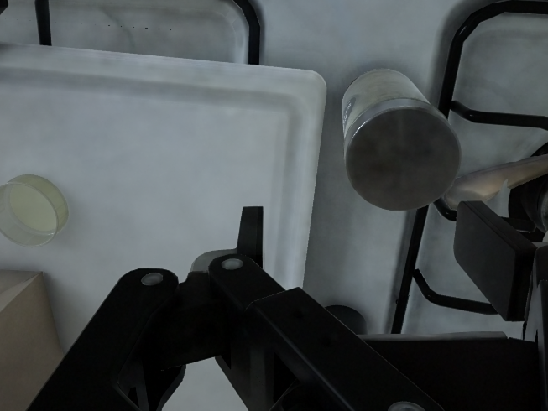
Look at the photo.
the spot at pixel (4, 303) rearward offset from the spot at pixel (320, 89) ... 4.1 centimeters
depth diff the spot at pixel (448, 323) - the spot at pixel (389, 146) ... 17.8 centimeters
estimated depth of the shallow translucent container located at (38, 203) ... 27.3 centimeters
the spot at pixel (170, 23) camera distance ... 28.3 centimeters
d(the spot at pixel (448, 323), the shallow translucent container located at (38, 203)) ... 29.6 centimeters
